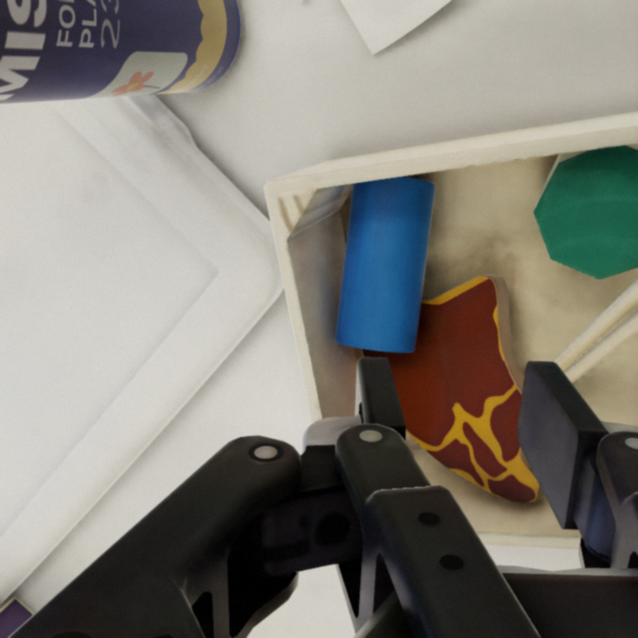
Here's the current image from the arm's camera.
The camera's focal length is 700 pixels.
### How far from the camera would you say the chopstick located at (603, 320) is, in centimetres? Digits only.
21.8

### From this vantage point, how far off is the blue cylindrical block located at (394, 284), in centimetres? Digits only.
24.5

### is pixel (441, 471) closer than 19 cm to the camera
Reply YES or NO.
NO

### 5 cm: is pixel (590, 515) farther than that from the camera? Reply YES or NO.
YES

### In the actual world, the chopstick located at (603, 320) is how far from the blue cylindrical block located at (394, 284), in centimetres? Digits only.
6.9

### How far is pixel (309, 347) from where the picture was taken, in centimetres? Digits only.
24.0

